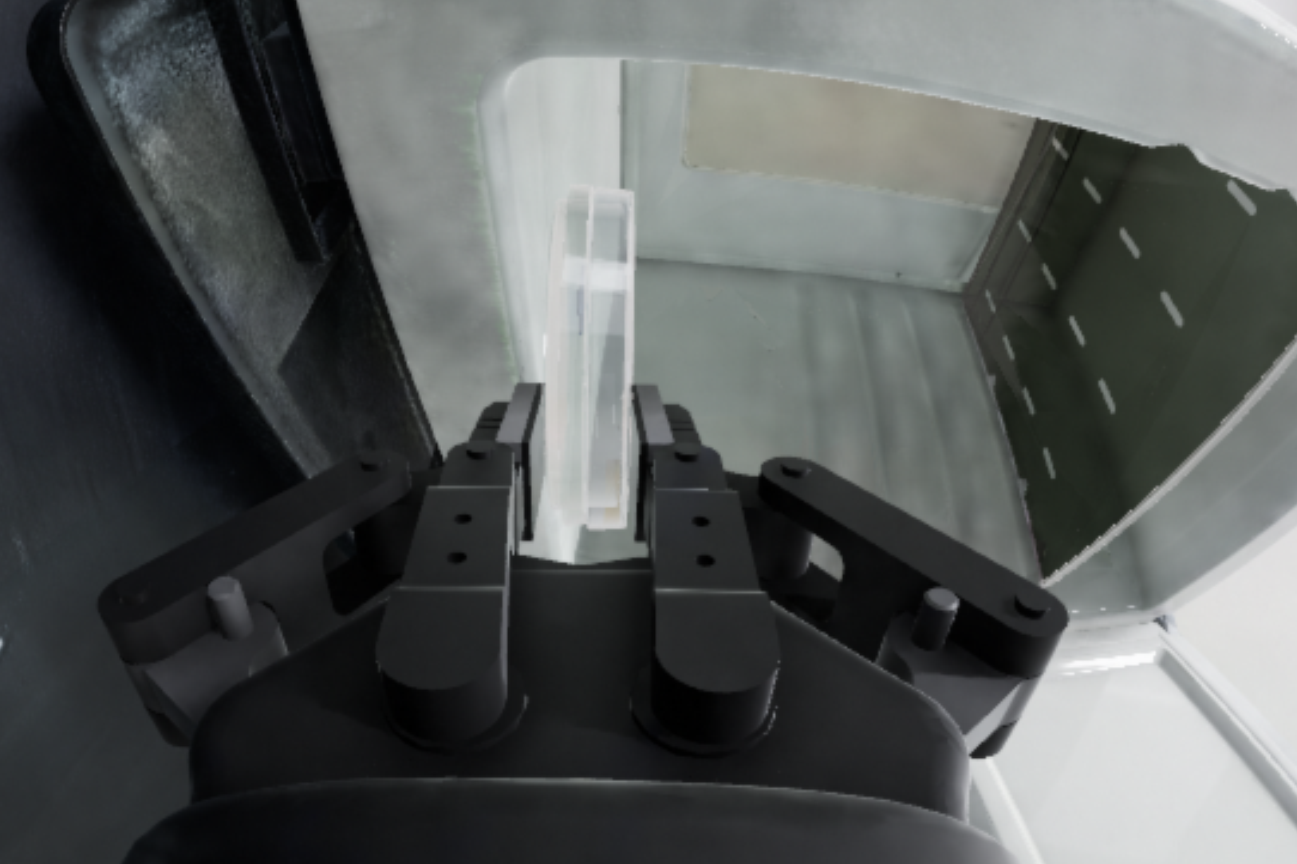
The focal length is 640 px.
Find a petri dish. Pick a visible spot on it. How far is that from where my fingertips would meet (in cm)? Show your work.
Where the fingertips would meet: pixel (585, 432), depth ≈ 15.1 cm
Petri dish: pixel (565, 420), depth ≈ 13.7 cm
Ahead = object depth - fingertip depth = 13.7 - 15.1 = -1.4 cm
Right of the fingertips ≈ -0.4 cm
Down from the fingertips ≈ -0.4 cm
Straight-line distance = √(ahead² + right² + down²) = √((-1.4)² + (-0.4)² + (-0.4)²) = 1.5 cm
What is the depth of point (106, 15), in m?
0.06
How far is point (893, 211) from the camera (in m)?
0.41
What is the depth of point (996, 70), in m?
0.09
